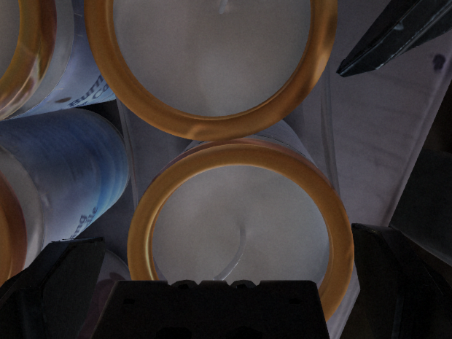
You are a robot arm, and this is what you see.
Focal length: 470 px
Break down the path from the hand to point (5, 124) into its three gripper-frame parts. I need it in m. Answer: left by 0.087 meters, then up by 0.030 meters, then forward by 0.032 meters
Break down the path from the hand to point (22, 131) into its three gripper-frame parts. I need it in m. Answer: left by 0.081 meters, then up by 0.027 meters, then forward by 0.032 meters
